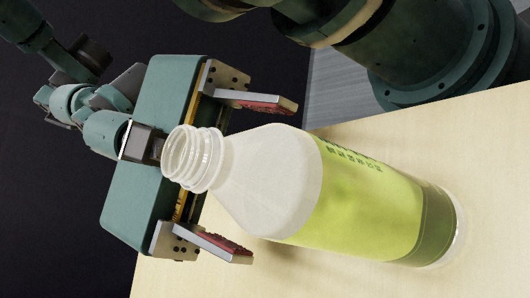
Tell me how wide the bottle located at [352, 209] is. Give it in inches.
2.3 inches
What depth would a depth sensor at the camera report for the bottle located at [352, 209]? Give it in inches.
8.8 inches
